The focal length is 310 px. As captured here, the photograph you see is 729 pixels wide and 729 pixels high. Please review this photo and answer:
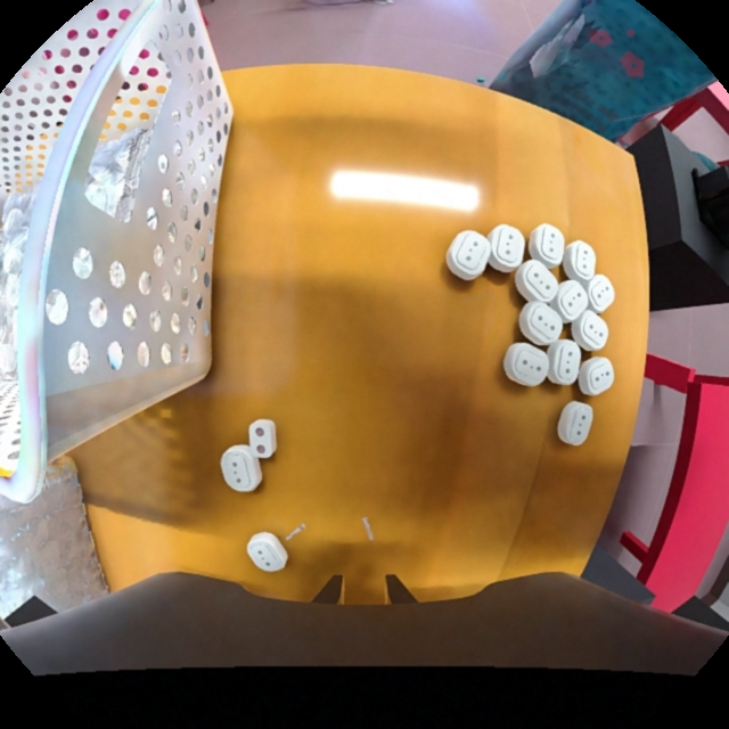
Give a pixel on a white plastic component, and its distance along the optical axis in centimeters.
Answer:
[512,255], 13.0 centimeters

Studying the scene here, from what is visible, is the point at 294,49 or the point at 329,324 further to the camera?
the point at 294,49

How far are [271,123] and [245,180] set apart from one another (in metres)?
0.042

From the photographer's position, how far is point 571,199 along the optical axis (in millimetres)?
140

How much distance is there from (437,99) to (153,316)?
201 mm

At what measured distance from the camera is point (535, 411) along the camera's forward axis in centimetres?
14.6

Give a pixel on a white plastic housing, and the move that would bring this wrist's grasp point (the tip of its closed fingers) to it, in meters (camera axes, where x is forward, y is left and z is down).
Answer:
[236,468], offset (0.028, 0.061, -0.040)

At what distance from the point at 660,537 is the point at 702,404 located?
0.226 meters

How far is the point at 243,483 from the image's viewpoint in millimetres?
135

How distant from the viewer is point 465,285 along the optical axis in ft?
0.469

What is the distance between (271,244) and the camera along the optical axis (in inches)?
5.59

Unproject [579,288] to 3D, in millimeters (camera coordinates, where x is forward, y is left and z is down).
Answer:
(130, -109, -39)

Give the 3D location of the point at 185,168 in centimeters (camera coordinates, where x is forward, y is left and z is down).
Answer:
(9.5, 7.3, -8.0)

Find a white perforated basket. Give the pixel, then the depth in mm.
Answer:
[44,418], 36 mm

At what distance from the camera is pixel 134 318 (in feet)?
0.429

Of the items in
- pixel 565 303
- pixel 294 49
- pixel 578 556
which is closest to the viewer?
pixel 565 303

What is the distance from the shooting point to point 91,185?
0.408ft

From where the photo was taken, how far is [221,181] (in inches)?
5.52

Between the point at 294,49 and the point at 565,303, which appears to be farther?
the point at 294,49

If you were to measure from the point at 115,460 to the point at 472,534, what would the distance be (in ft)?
0.722
